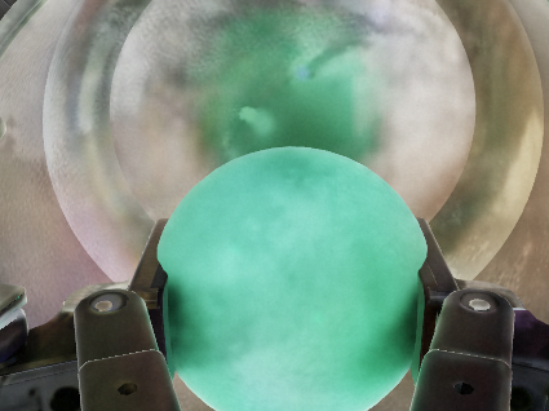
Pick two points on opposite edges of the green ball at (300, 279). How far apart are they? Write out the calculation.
Real size ≈ 4.6 cm
Endpoints: (168, 279), (417, 279)
Apparent size = 417 − 168 = 249 px
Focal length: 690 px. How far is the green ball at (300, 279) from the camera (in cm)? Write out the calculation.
Depth = focal length × real size ÷ apparent size = 690 × 4.6 ÷ 249 = 12.7 cm
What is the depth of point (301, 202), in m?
0.125
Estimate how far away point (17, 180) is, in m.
0.149
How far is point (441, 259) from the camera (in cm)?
13.6
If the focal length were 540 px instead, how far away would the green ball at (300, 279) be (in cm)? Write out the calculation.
Depth = focal length × real size ÷ apparent size = 540 × 4.6 ÷ 249 = 10.0 cm
